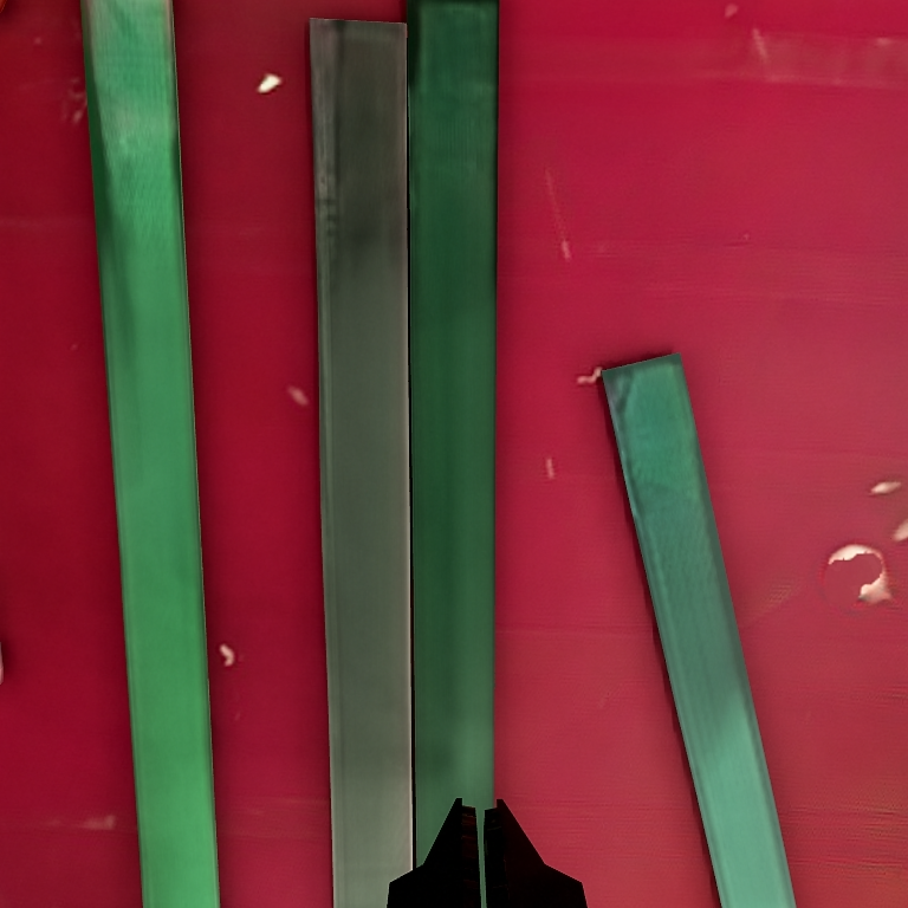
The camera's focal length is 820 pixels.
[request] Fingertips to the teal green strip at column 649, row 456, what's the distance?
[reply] 7.5 centimeters
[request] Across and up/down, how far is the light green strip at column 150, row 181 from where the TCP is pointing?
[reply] 6.2 centimeters to the left; 11.8 centimeters up
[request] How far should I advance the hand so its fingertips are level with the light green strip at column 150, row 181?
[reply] 1.4 centimeters
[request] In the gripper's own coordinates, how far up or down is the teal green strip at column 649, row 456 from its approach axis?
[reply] 6.6 centimeters up
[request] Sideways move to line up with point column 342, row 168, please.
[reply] 2.6 centimeters to the left
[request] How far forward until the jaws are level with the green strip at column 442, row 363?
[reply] 1.5 centimeters
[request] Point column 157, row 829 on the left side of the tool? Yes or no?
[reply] yes
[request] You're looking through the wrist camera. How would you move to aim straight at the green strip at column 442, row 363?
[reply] 0.7 centimeters to the left; 8.4 centimeters up
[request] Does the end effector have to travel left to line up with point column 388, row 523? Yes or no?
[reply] yes
